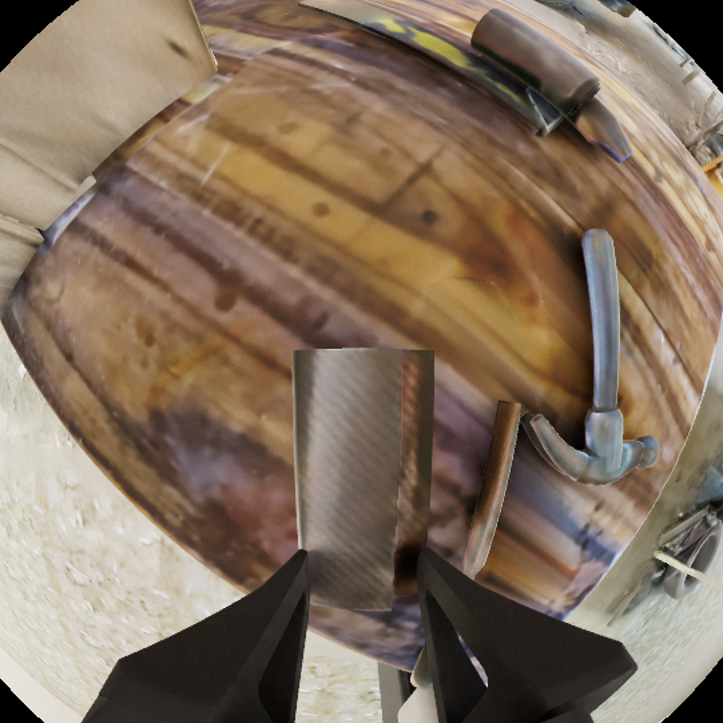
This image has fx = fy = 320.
### how far away is the curved grey-brown sheet at (357, 416) from the camera in this shot
(in cm) No need to be exact.
9

### Straight-line distance, the dark handled chisel at (489, 491) to the curved grey-brown sheet at (357, 416)? (in cm) No need to be exact.
13

### Taking depth into account, what's the distance between the point at (666, 364) and the brown cylinder at (524, 59)? (in cm) No need to be exact.
28

### Estimate how far from the lens the brown cylinder at (524, 59) is. (in cm) No need to be exact.
15

### Give me the range from the camera to the dark handled chisel at (489, 491). (in cm) No need to be exact.
17

### How much distance lies between the point at (39, 336) and the point at (215, 555), point to point? (in cm) No need to be exact.
24

